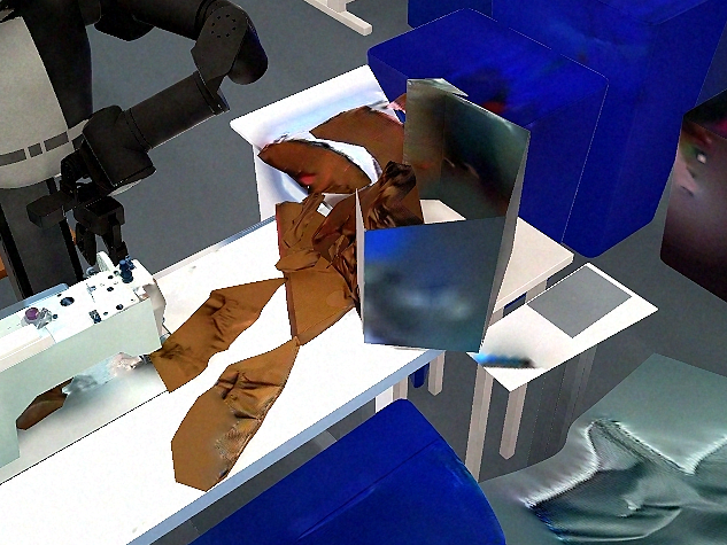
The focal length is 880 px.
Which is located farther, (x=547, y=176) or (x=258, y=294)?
(x=547, y=176)

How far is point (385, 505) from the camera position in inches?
60.16

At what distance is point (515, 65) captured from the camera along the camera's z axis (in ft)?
8.073

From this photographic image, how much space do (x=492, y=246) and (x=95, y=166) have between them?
68.9cm

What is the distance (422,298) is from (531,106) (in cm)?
94.1

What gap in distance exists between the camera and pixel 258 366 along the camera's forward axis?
1629mm

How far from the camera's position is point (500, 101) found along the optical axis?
2.330 meters

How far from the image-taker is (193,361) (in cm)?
164.6

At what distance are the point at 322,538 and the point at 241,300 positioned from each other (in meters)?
0.517

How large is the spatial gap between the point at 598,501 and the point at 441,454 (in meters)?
0.356

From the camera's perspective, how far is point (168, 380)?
5.295 ft

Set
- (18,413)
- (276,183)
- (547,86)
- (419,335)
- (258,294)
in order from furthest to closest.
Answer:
(547,86)
(276,183)
(258,294)
(419,335)
(18,413)

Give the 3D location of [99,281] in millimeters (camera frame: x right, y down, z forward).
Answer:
(-449, 16, 1505)

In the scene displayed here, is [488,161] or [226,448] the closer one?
[226,448]

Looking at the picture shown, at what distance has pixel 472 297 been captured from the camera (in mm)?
1588

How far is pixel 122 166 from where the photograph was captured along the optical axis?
56.91 inches

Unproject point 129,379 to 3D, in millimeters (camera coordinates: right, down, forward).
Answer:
(-430, 196, 1621)
